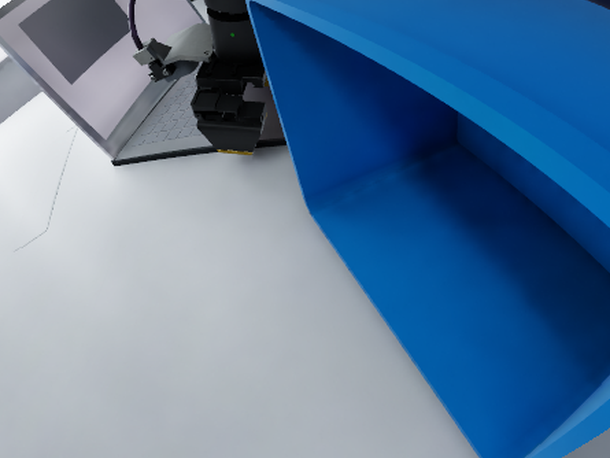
Depth of the spot at [40, 98] from the viewer?
a. 36.4 centimetres
b. 97.6 centimetres
c. 59.6 centimetres
d. 160.0 centimetres
b
What distance is the blue crate at [538, 321] from the camera at?
a. 2.0 centimetres
b. 4.4 centimetres
c. 9.5 centimetres
d. 20.7 centimetres
d
What's the camera depth reading for the spot at [376, 383]?
a. 14.6 centimetres
b. 22.2 centimetres
b
How far do you reckon the spot at [487, 222] is from the blue crate at [538, 321]?
a. 8.2 centimetres
b. 3.9 centimetres
a
Depth reading at the spot at [19, 41]?
a. 188.9 centimetres
b. 110.0 centimetres
c. 64.1 centimetres
d. 37.3 centimetres
d
What depth would a depth sensor at the camera report for the spot at [89, 421]?
a. 3.5 centimetres
b. 6.8 centimetres
c. 13.3 centimetres
d. 25.9 centimetres
d
